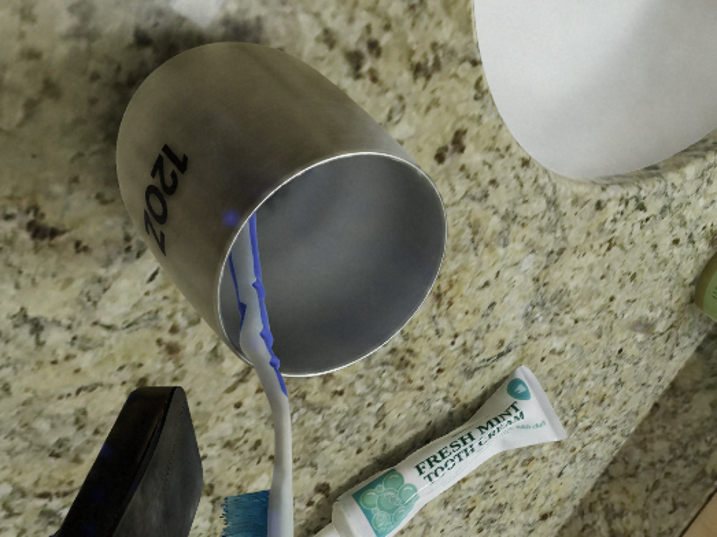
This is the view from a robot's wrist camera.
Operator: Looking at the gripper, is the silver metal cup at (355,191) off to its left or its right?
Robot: left
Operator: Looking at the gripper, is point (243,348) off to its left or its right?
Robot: left
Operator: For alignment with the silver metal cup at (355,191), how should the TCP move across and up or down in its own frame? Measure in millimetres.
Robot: 42 mm left, then 49 mm down
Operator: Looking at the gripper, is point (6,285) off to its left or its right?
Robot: left
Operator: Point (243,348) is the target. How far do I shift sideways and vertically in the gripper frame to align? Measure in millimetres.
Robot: 63 mm left, then 54 mm down
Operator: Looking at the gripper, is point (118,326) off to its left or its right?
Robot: left
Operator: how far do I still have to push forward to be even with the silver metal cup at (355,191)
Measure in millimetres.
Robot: roughly 173 mm
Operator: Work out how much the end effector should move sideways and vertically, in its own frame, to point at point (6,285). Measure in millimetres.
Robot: 170 mm left, then 76 mm down
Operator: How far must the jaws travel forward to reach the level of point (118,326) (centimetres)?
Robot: roughly 17.0 cm
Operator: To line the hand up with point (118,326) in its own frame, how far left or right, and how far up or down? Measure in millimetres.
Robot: 143 mm left, then 110 mm down
